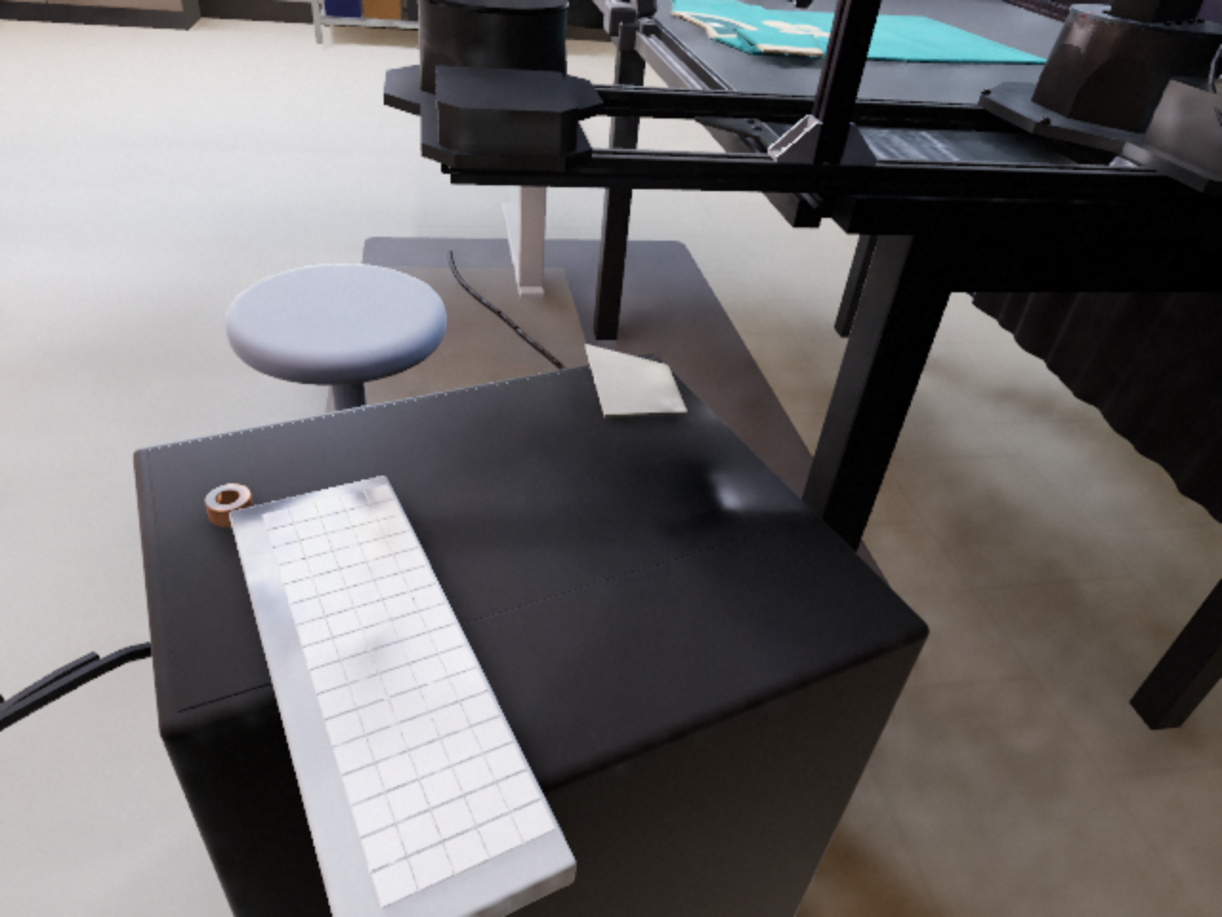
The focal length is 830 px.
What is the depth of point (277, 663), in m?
0.50
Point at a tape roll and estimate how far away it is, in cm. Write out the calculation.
Position in the image: (218, 511)
Edge pixels: (210, 520), (244, 486)
Span in pixels = √((244 − 210)² + (520 − 486)²) = 48 px
Actual span ≈ 3.4 cm
Depth = focal length × actual span ÷ span in pixels = 830 × 3.4 ÷ 48 = 58.8 cm
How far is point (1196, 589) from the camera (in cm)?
141.8
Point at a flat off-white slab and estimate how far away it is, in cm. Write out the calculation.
Position in the image: (632, 379)
Edge pixels: (593, 381), (673, 378)
Span in pixels = √((673 − 593)² + (381 − 378)²) = 80 px
Actual span ≈ 8.1 cm
Depth = focal length × actual span ÷ span in pixels = 830 × 8.1 ÷ 80 = 84.0 cm
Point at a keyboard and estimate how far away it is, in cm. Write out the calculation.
Position in the image: (442, 740)
Edge pixels: (286, 734), (488, 682)
Span in pixels = √((488 − 286)² + (734 − 682)²) = 209 px
Actual span ≈ 11.5 cm
Depth = focal length × actual span ÷ span in pixels = 830 × 11.5 ÷ 209 = 45.7 cm
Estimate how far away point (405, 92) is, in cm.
57.2
